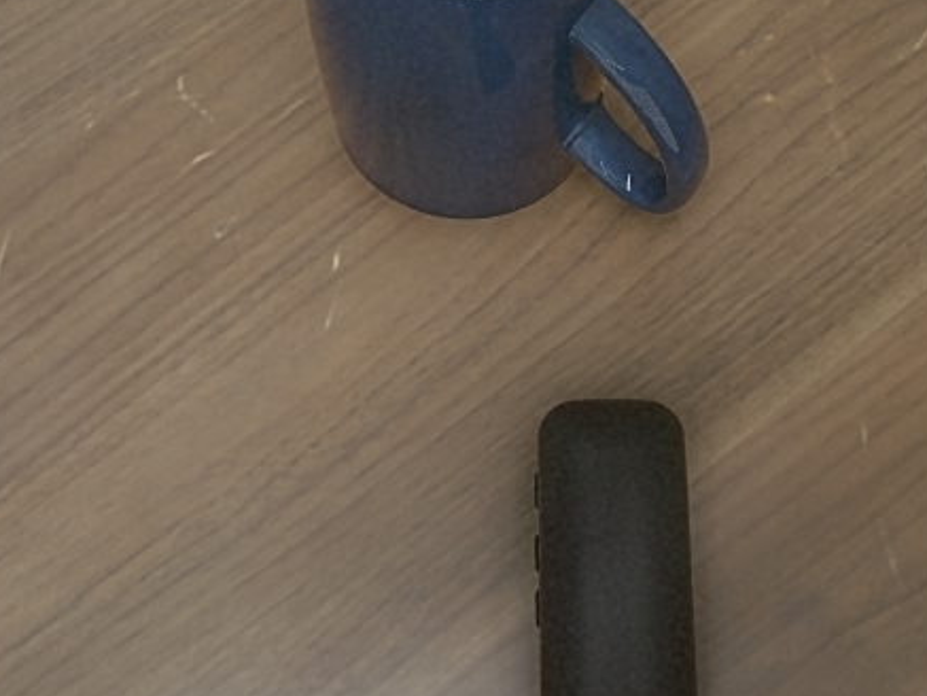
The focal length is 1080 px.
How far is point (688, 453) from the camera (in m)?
0.31
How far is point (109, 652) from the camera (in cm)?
29.0
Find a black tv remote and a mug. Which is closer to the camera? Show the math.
Black tv remote: pixel (624, 637), depth ≈ 27.6 cm
Mug: pixel (471, 51), depth ≈ 24.4 cm
Comparison: 24.4 < 27.6
Closer to the camera: mug
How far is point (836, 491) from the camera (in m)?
0.31
